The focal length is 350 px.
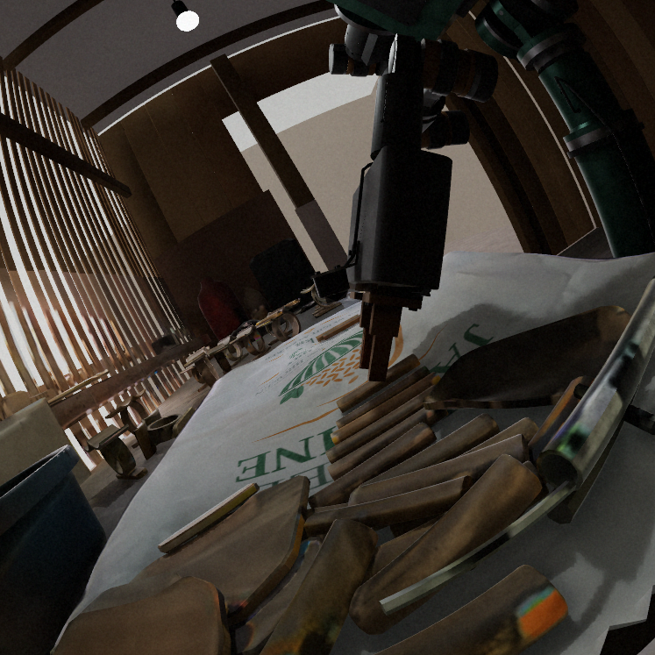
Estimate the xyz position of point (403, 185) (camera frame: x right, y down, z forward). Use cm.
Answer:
(4.6, -8.6, 19.4)

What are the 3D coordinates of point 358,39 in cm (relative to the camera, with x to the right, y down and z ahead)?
(6.5, -60.9, 55.4)

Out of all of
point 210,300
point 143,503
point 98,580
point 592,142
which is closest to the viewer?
point 98,580

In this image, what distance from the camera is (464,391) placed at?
0.602 feet

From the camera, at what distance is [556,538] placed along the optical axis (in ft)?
0.242

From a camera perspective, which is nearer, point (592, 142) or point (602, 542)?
point (602, 542)

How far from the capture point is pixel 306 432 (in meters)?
0.270

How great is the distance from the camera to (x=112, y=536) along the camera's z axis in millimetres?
199

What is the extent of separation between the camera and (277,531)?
12.7cm

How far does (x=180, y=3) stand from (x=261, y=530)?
3.637ft

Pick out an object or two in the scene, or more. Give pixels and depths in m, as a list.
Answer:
- rod (409, 366): 0.270 m
- silver metal tube (565, 466): 0.076 m

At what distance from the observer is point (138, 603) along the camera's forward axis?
9.2 centimetres

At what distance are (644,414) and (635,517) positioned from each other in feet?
0.101

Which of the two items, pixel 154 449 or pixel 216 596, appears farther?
pixel 154 449

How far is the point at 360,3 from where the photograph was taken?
409 mm

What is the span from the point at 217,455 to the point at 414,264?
0.785 feet

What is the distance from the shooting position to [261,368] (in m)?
0.578

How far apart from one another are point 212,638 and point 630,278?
27.3cm
